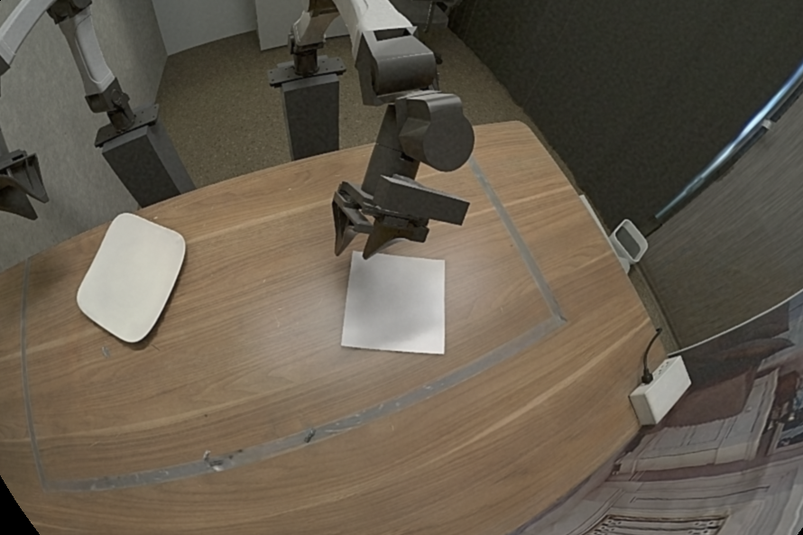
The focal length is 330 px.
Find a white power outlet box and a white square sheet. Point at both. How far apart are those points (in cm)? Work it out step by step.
White power outlet box: at (662, 397), depth ~ 43.7 cm
White square sheet: at (410, 307), depth ~ 49.8 cm
Gap in the image plane ~ 49.0 cm
Depth gap = 49.8 - 43.7 = 6.1 cm
Distance = sqrt(gap in the image plane**2 + depth gap**2) = sqrt(49.0**2 + 6.1**2) = 49.4 cm
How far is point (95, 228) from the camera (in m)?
0.44
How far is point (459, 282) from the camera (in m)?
0.54
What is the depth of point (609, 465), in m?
0.40
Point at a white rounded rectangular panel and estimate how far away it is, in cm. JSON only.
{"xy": [133, 298], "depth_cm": 40.5}
